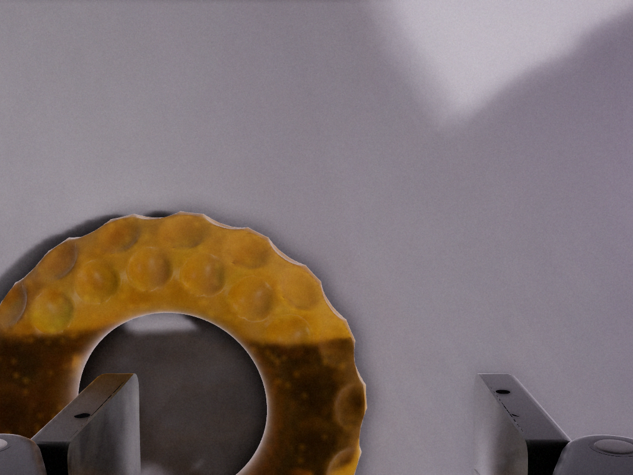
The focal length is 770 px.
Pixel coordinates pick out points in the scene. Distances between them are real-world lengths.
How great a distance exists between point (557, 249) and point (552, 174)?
0.018 meters

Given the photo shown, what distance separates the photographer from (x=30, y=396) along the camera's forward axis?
6.44 inches

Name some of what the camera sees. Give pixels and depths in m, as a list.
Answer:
- yellow-orange ring (315, 384): 0.165 m

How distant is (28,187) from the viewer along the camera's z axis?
0.603ft

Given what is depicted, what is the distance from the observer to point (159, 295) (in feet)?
0.534

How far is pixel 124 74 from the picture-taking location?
0.182 metres

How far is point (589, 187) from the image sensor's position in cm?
18.3

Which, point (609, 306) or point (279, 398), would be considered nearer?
point (279, 398)

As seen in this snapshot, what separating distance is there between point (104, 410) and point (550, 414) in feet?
0.382

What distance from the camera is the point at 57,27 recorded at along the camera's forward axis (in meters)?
0.181

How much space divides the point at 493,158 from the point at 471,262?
26 mm

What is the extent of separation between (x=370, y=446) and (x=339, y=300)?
37 mm

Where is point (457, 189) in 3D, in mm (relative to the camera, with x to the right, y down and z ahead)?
(34, -11, 184)

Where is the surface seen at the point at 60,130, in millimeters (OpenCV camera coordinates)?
(-61, -25, 183)

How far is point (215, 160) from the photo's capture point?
0.183 metres

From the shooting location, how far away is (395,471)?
0.615ft
